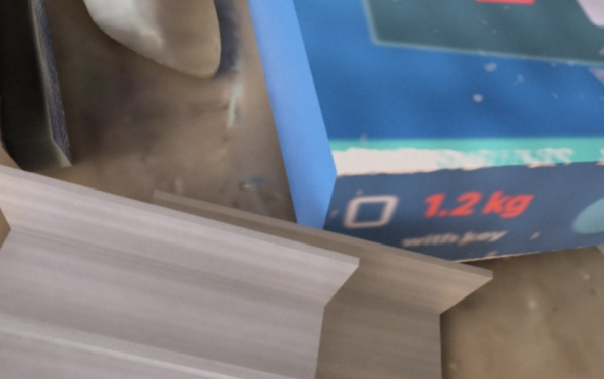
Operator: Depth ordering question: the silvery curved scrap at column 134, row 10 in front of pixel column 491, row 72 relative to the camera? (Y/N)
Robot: N
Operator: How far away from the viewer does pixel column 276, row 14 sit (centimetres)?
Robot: 17.0cm
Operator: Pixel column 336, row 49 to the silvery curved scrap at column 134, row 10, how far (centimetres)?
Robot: 9.4cm
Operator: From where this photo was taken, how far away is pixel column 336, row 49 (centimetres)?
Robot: 14.3cm
